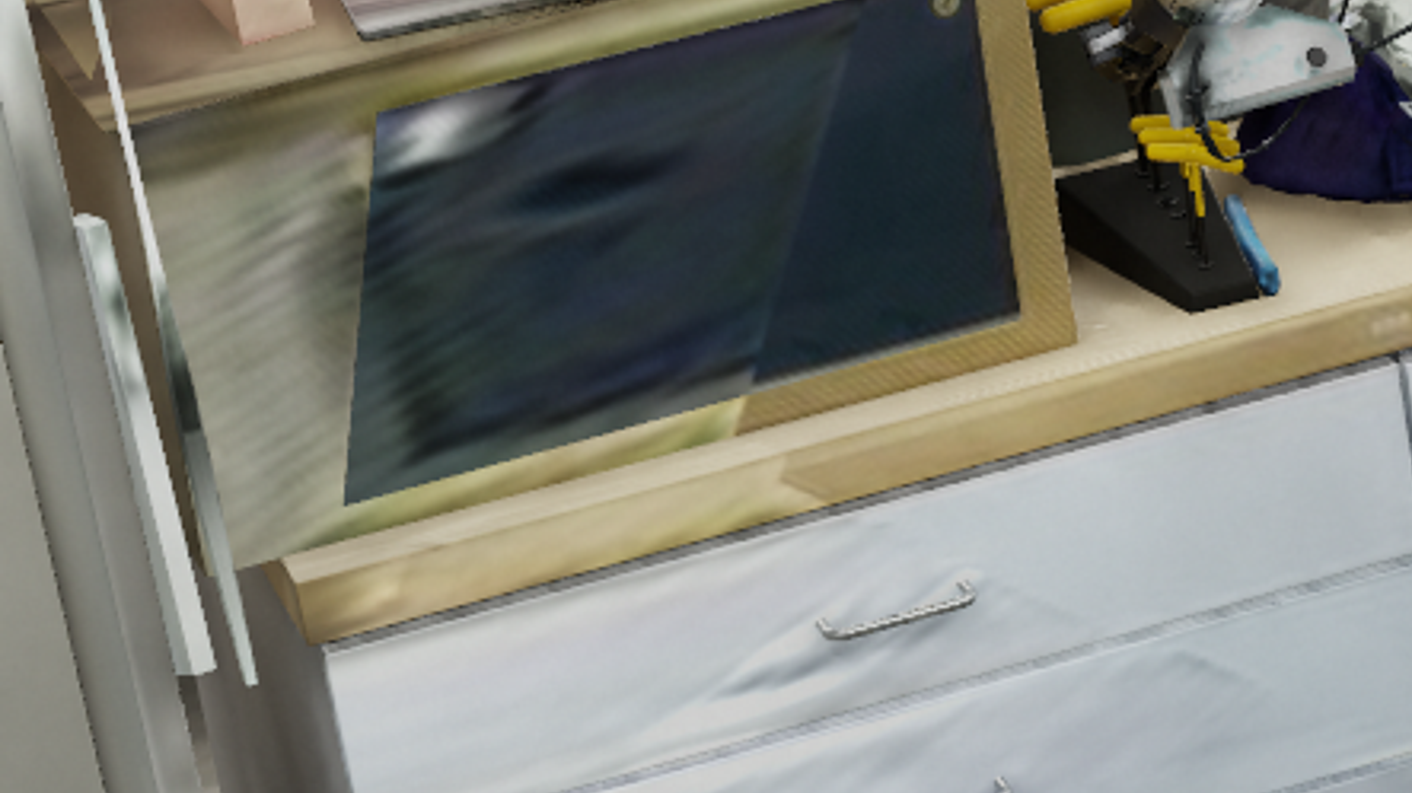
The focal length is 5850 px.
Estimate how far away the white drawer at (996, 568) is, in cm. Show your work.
Real size ≈ 76.0 cm
Edge pixels: (341, 747), (1411, 456)
Apparent size = √((1411 − 341)² + (747 − 456)²) = 1109 px
Depth = focal length × real size / apparent size = 5850 × 76.0 / 1109 = 400.9 cm
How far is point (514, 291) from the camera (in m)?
3.843
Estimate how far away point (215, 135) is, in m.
3.758
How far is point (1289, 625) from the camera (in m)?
4.011
